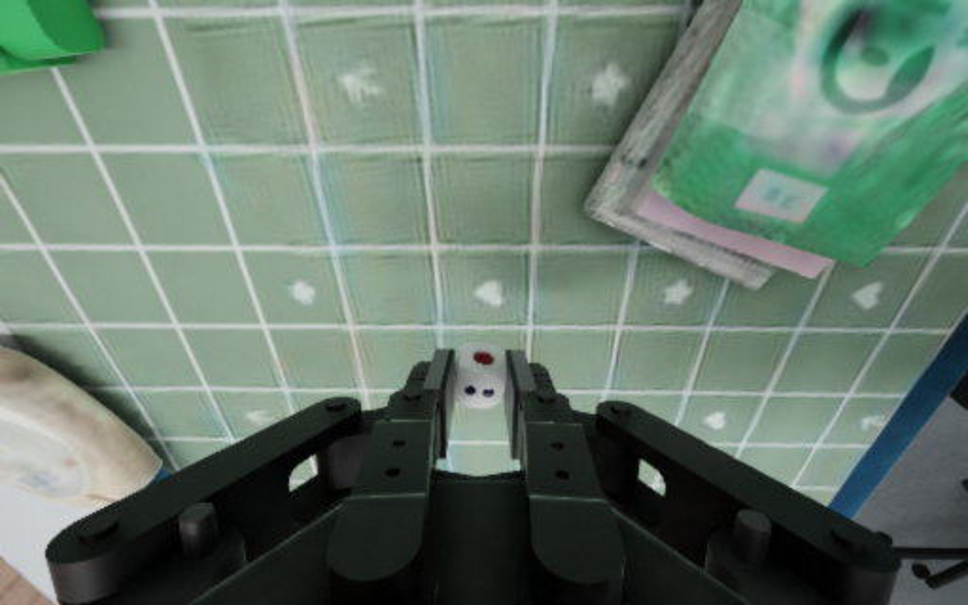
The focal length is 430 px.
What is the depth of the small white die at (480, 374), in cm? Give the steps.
Physical size ≈ 2.3 cm
Endpoints: (480, 342), (480, 407)
Size in pixels = 407 - 342 = 65 px
Distance = focal length × physical size / size in pixels = 430 × 2.3 / 65 = 15.2 cm
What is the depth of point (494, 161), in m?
0.190
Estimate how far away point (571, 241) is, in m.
0.210
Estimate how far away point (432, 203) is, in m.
0.200
